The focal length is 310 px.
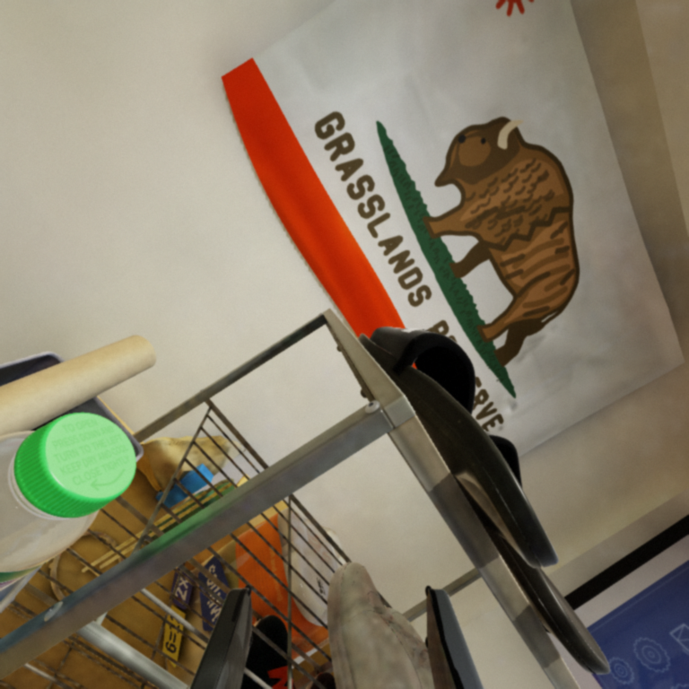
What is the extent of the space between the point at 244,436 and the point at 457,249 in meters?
0.82

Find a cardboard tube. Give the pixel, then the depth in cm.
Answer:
[46,385], 27.6 cm

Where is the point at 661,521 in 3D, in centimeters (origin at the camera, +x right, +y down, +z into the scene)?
(123.2, 68.8, 119.8)

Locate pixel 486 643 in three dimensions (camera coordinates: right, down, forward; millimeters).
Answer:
(540, 1136, 1171)

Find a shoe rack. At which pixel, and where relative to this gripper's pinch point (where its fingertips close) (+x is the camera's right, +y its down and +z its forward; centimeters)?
(405, 432), offset (3.2, -4.4, 5.2)

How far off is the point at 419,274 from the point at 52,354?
2.546 ft

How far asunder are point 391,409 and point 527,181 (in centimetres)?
96.8

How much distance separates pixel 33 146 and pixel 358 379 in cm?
95.2

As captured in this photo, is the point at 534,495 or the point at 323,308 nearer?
the point at 323,308

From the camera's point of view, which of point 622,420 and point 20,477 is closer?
point 20,477

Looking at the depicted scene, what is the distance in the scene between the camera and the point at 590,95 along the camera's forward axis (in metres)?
0.82

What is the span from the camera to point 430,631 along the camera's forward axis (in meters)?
0.10

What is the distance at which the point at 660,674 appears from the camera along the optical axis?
905 mm

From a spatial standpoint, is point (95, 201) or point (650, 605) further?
point (650, 605)

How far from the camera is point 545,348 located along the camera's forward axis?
38.73 inches

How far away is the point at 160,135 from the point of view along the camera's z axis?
0.71 metres

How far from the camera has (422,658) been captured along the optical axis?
1.083 ft

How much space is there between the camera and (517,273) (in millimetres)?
907

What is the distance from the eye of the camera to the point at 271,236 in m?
0.79
